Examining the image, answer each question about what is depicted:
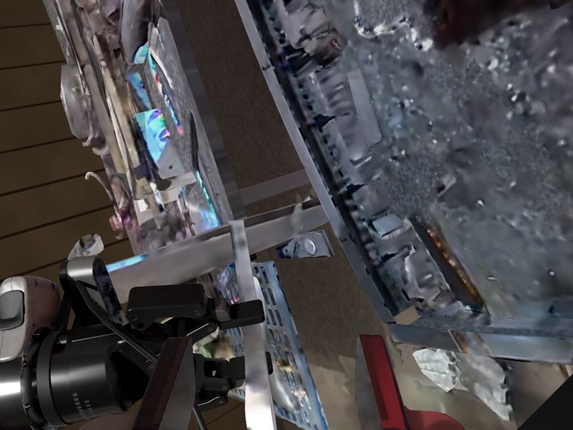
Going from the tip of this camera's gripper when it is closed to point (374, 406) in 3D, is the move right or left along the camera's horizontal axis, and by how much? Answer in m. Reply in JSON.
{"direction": "right", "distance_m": 0.023}

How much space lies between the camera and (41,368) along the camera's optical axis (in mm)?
355

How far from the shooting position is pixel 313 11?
29.12 inches

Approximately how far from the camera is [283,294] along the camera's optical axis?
701mm

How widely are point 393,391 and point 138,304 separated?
282 millimetres

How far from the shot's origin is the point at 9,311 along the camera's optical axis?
1.210 feet

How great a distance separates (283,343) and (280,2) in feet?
1.791

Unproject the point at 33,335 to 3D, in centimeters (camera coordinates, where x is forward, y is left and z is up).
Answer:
(37.5, 20.4, -9.7)

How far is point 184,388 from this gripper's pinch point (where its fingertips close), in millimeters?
28

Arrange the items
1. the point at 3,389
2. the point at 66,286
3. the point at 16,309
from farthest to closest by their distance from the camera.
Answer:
the point at 66,286, the point at 16,309, the point at 3,389

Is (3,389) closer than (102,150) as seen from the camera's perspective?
Yes

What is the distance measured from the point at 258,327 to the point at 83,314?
182mm

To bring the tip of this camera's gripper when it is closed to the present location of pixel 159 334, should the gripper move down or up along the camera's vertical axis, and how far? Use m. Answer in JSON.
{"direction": "down", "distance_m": 0.054}

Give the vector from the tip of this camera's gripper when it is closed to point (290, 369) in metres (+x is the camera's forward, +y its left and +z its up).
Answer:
(0.615, -0.010, -0.207)

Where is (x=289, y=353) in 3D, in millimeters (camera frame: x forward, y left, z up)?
(742, -5, -220)

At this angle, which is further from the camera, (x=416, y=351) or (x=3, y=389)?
(x=416, y=351)

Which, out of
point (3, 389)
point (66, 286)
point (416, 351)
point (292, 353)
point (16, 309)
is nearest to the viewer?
point (3, 389)

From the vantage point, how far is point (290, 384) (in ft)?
2.523

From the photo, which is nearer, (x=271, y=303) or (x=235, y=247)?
(x=235, y=247)

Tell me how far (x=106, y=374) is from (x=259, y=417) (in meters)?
0.161

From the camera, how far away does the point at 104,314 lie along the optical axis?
378 millimetres

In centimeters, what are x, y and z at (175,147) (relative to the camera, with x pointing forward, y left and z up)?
(83.5, 20.0, 12.2)

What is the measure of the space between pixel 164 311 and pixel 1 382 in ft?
0.426

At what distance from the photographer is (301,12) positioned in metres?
0.727

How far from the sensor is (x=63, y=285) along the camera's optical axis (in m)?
0.420

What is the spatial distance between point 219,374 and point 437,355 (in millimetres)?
1117

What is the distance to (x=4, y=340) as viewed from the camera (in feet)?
1.180
